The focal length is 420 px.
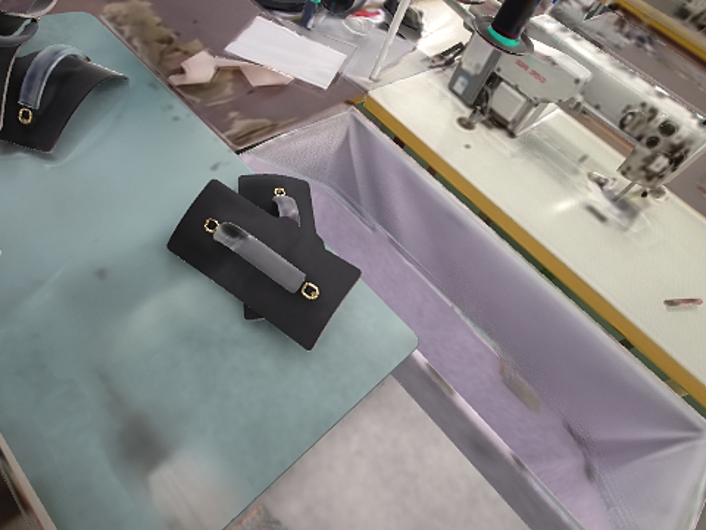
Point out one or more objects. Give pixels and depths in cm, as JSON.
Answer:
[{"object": "beige scraps", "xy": [261, 75], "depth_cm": 88.8}, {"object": "white paper sheet", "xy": [265, 40], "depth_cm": 97.3}]

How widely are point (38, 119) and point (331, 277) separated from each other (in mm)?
503

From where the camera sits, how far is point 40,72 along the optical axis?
58.9 centimetres

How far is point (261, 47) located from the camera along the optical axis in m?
0.95

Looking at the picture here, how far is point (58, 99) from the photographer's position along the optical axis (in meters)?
0.61

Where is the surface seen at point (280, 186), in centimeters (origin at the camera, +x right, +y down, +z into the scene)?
(-12.8, -12.7, 67.9)

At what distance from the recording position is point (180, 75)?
80.2 cm

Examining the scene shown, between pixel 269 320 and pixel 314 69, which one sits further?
pixel 314 69

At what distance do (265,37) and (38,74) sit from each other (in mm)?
529

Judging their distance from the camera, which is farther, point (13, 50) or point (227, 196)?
point (13, 50)

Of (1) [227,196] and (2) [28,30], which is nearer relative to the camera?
(1) [227,196]

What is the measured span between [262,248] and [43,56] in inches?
18.33

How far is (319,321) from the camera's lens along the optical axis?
0.53 meters

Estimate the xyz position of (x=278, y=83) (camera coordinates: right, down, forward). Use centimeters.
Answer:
(-17.1, -38.7, 89.4)

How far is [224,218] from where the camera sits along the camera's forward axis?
1.879 feet

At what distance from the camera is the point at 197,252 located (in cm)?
57.2

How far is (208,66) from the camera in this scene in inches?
33.25

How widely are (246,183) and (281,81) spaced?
1.147 feet
